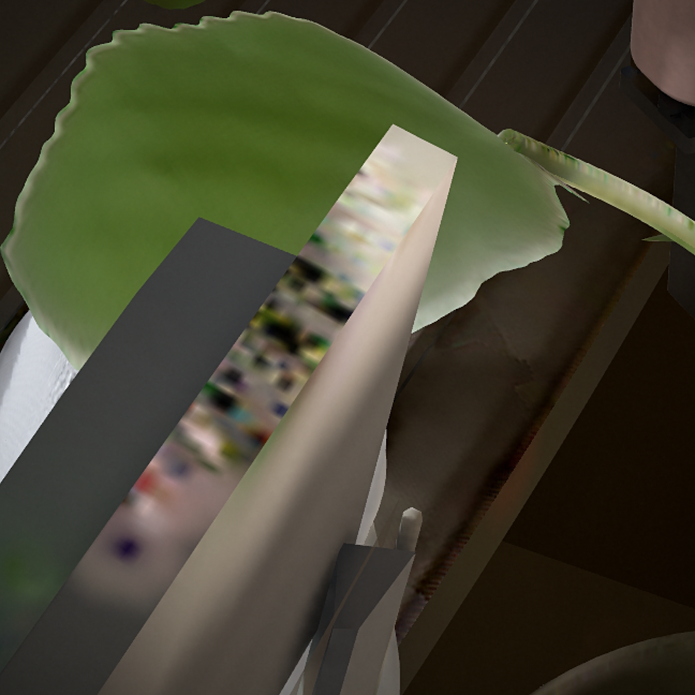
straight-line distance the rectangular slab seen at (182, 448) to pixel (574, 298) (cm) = 81
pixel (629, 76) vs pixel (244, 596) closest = pixel (244, 596)
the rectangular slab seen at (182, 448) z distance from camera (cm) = 19
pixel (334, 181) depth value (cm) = 42
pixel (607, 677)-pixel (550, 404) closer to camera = pixel (607, 677)
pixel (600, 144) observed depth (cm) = 103
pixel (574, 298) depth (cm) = 99
